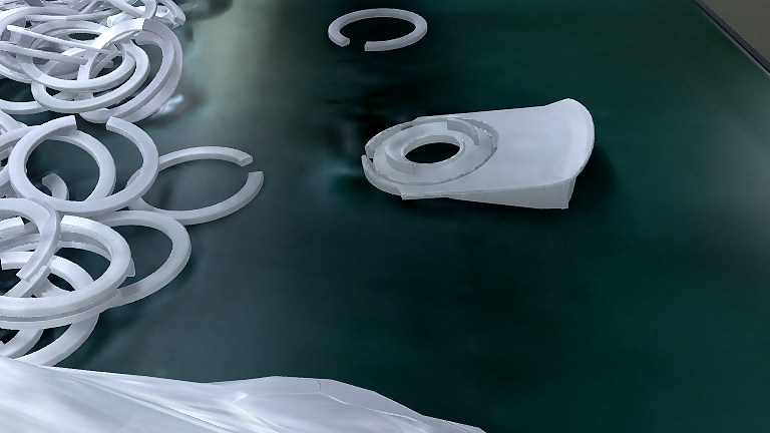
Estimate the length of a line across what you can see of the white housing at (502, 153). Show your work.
True span ≈ 8.7 cm
Edge pixels: (366, 153), (591, 153)
Apparent span = 591 − 366 = 225 px
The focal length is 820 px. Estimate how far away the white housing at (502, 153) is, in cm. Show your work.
Depth = focal length × true span ÷ apparent span = 820 × 8.7 ÷ 225 = 31.7 cm
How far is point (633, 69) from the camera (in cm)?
37.8
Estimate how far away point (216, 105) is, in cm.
36.9
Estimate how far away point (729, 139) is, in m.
0.322
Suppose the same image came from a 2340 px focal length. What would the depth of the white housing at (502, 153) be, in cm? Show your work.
Depth = focal length × true span ÷ apparent span = 2340 × 8.7 ÷ 225 = 90.5 cm
